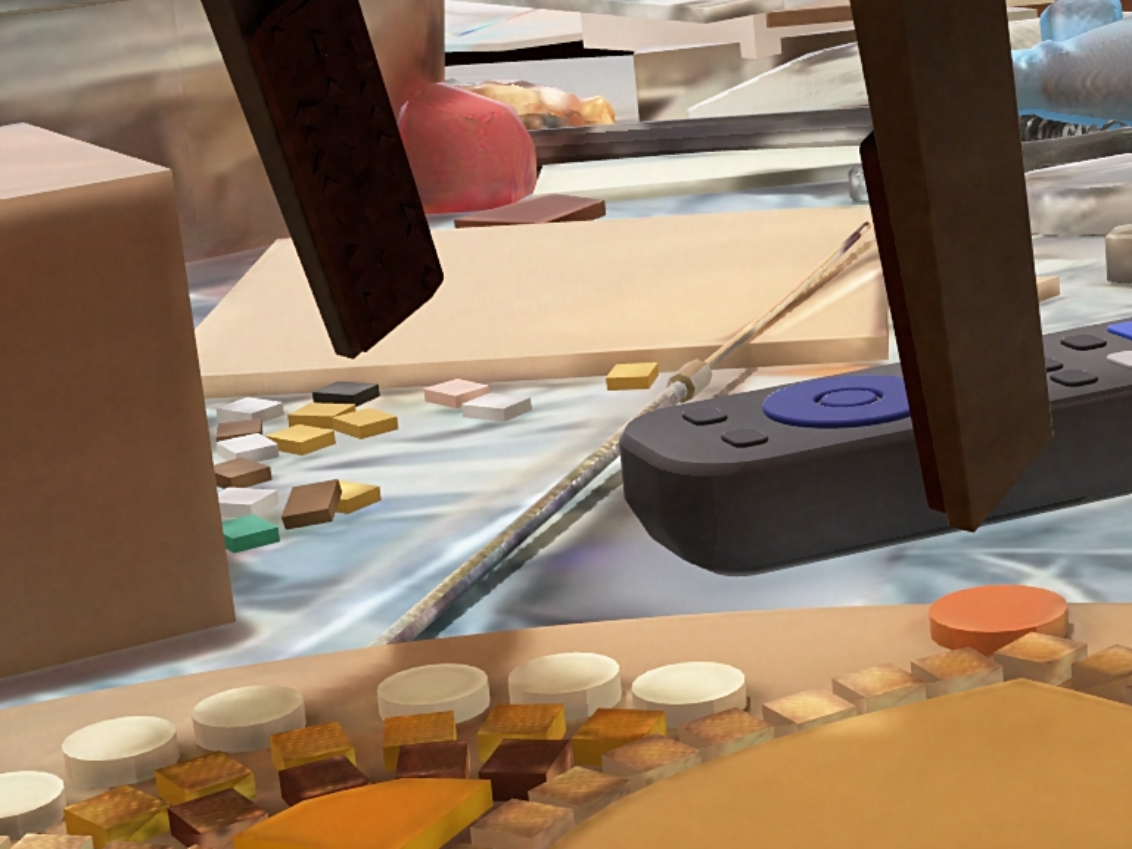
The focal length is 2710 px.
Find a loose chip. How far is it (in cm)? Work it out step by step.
Location: (434, 395)
Edges: (426, 401), (487, 386)
Size in pixels = sqrt((487 - 426)**2 + (401 - 386)**2) = 63 px
Real size ~ 1.3 cm
Distance = focal length * real size / size in pixels = 2710 * 1.3 / 63 = 55.9 cm
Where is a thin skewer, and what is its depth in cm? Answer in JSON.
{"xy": [423, 612], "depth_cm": 41.7}
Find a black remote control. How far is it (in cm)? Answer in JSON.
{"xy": [827, 467], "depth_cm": 42.0}
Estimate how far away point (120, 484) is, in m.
0.419
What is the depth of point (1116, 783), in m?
0.310
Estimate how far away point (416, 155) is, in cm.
74.9
